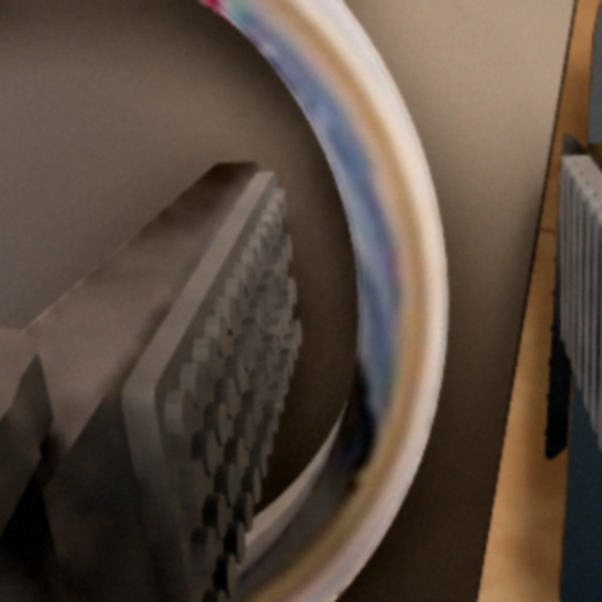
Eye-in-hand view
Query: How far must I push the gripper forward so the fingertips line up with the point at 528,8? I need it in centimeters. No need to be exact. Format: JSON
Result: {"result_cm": 2}
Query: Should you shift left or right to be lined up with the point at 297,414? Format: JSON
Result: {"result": "left"}
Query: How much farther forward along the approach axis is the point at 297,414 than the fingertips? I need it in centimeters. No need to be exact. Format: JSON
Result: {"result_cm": 1}
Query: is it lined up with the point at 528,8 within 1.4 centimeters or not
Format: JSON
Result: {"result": false}
